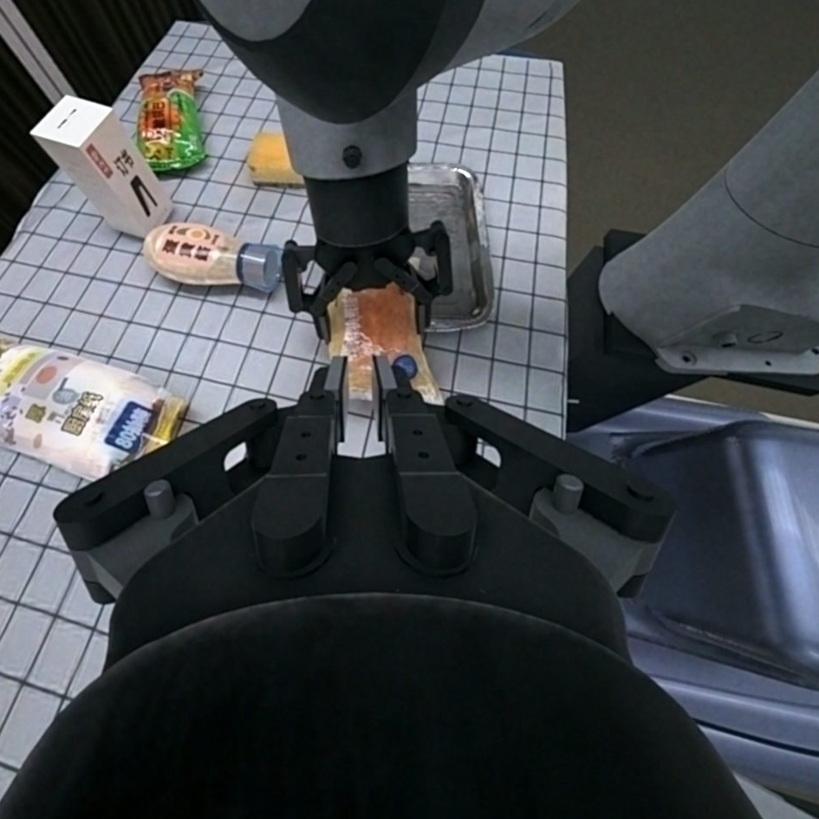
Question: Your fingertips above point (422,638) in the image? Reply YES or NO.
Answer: YES.

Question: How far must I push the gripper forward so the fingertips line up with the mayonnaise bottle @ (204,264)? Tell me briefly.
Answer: 27.1 cm ahead.

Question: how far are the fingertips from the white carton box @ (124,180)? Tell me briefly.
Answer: Approximately 42.6 cm.

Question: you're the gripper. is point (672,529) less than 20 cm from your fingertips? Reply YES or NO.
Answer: NO

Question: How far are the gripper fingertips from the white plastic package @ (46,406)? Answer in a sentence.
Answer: I estimate 32.1 cm.

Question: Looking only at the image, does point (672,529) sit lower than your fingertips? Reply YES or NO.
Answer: YES.

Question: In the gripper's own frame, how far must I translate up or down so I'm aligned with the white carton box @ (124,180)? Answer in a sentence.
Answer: It's 10.5 cm up.

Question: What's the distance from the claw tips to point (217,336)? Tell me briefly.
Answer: roughly 30.7 cm

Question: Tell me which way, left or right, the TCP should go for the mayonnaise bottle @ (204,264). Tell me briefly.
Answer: My answer: left.

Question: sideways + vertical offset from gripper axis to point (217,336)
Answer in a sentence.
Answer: It's 16.3 cm left and 5.9 cm down in the gripper's frame.

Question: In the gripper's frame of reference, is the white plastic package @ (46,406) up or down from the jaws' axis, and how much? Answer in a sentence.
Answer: It's 8.8 cm down.

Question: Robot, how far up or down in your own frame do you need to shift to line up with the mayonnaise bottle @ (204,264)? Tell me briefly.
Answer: Approximately 1.9 cm up.

